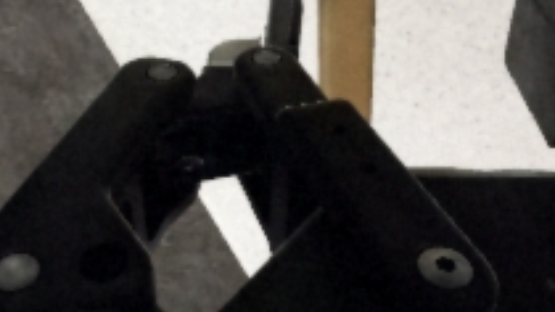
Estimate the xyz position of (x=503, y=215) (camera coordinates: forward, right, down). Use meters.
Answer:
(0.098, 0.030, 0.008)

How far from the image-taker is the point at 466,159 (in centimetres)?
46.0

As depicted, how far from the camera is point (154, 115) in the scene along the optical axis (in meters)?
0.113

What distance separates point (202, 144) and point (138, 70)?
0.017m

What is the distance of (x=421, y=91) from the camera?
1.318 feet

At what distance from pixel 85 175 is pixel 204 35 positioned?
0.878ft

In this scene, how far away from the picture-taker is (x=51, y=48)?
1588 mm

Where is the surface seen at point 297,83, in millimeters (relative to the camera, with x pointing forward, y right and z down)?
(119, 3, -12)

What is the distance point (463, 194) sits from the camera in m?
0.102

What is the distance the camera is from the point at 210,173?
130mm

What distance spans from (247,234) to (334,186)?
0.440 metres

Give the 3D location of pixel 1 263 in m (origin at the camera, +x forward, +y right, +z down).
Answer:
(0.085, -0.032, 0.012)

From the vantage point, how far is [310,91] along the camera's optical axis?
0.117 meters

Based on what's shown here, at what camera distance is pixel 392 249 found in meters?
0.083

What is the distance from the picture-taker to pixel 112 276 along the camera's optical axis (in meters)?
0.091
